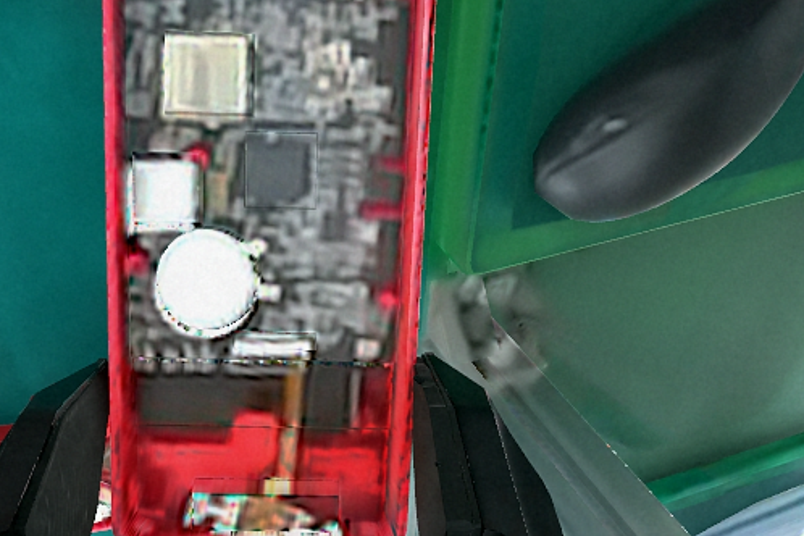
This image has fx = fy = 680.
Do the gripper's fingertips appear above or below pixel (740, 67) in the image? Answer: Below
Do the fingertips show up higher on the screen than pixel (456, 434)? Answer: Yep
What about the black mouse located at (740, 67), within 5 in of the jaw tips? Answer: Nope
